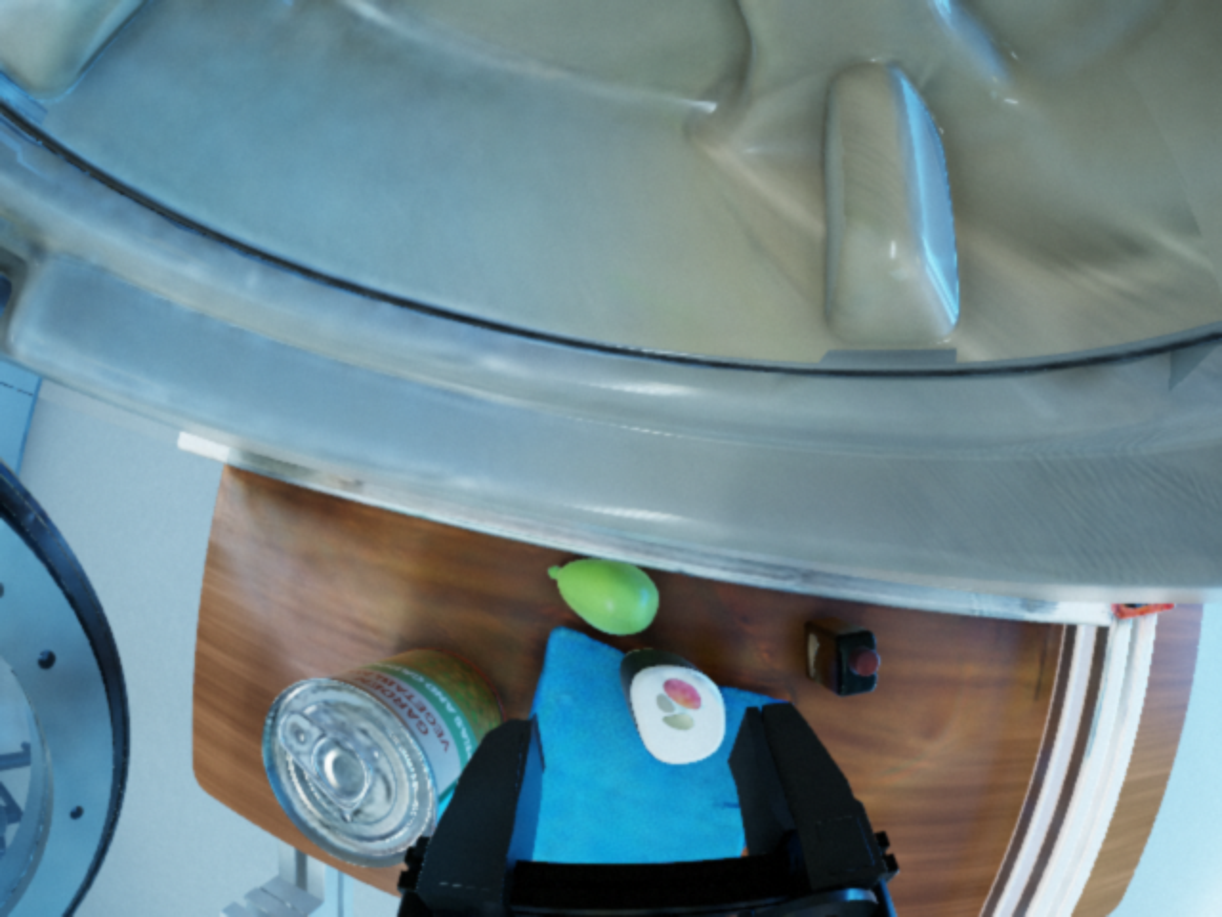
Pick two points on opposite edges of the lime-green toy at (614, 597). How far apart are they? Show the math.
Actual span ≈ 3.5 cm
Edges: (563, 597), (658, 597)
Apparent span = 658 − 563 = 95 px
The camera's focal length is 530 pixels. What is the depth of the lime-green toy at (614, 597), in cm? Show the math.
Distance from the camera = focal length × actual span / apparent span = 530 × 3.5 / 95 = 19.5 cm
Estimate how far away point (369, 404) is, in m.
0.13
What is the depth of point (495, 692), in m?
0.20
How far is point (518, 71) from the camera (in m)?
0.13
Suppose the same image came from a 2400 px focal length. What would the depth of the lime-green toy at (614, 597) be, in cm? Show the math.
Distance from the camera = focal length × actual span / apparent span = 2400 × 3.5 / 95 = 88.4 cm
